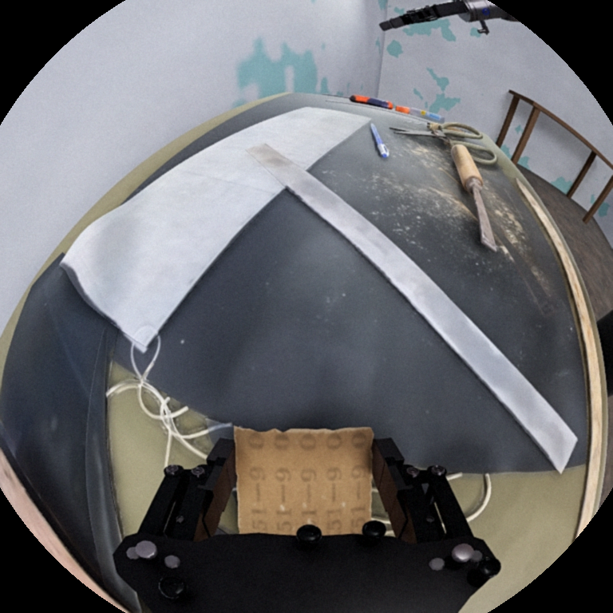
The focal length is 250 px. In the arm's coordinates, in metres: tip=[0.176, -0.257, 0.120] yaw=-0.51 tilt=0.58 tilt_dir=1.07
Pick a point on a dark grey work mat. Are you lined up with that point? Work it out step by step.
Dark grey work mat: pixel (323, 363)
Where the gripper would land: (305, 451)
Offset right in the image ≈ 0.011 m
Offset up in the image ≈ 0.052 m
Image right, in the arm's axes = (cos(yaw), sin(yaw)) = (cos(-0.51), sin(-0.51)) = (0.873, -0.488)
Image up, in the arm's axes = (-sin(yaw), cos(yaw)) = (0.488, 0.873)
Move = offset right * image right + offset up * image up = 0.011 * (0.873, -0.488) + 0.052 * (0.488, 0.873) = (0.035, 0.040) m
Target = tip + move = (0.176, -0.257) + (0.035, 0.040) = (0.211, -0.217) m
Distance to move = sqrt(0.035^2 + 0.040^2) = 0.053 m
Lined up (within 0.02 m)? 0.053 >= 0.02, so no
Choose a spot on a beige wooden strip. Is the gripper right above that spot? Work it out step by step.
Beige wooden strip: pixel (583, 313)
Where the gripper would land: (305, 451)
Offset right in the image ≈ 0.286 m
Offset up in the image ≈ 0.072 m
Image right, in the arm's axes = (cos(yaw), sin(yaw)) = (cos(-0.51), sin(-0.51)) = (0.873, -0.488)
Image up, in the arm's axes = (-sin(yaw), cos(yaw)) = (0.488, 0.873)
Move = offset right * image right + offset up * image up = 0.286 * (0.873, -0.488) + 0.072 * (0.488, 0.873) = (0.285, -0.077) m
Target = tip + move = (0.176, -0.257) + (0.285, -0.077) = (0.461, -0.334) m
Distance to move = sqrt(0.285^2 + (-0.077)^2) = 0.295 m
Lined up (within 0.02 m)? 0.295 >= 0.02, so no
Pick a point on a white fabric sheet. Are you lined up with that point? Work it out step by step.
White fabric sheet: pixel (207, 208)
Where the gripper would land: (305, 451)
Offset right in the image ≈ -0.098 m
Offset up in the image ≈ 0.202 m
Image right, in the arm's axes = (cos(yaw), sin(yaw)) = (cos(-0.51), sin(-0.51)) = (0.873, -0.488)
Image up, in the arm's axes = (-sin(yaw), cos(yaw)) = (0.488, 0.873)
Move = offset right * image right + offset up * image up = -0.098 * (0.873, -0.488) + 0.202 * (0.488, 0.873) = (0.013, 0.224) m
Target = tip + move = (0.176, -0.257) + (0.013, 0.224) = (0.189, -0.033) m
Distance to move = sqrt(0.013^2 + 0.224^2) = 0.224 m
Lined up (within 0.02 m)? 0.224 >= 0.02, so no
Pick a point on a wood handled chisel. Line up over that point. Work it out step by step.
Wood handled chisel: pixel (468, 175)
Where the gripper would land: (305, 451)
Offset right in the image ≈ 0.209 m
Offset up in the image ≈ 0.273 m
Image right, in the arm's axes = (cos(yaw), sin(yaw)) = (cos(-0.51), sin(-0.51)) = (0.873, -0.488)
Image up, in the arm's axes = (-sin(yaw), cos(yaw)) = (0.488, 0.873)
Move = offset right * image right + offset up * image up = 0.209 * (0.873, -0.488) + 0.273 * (0.488, 0.873) = (0.316, 0.136) m
Target = tip + move = (0.176, -0.257) + (0.316, 0.136) = (0.492, -0.121) m
Distance to move = sqrt(0.316^2 + 0.136^2) = 0.344 m
Lined up to begin with (within 0.02 m)? 0.344 >= 0.02, so no
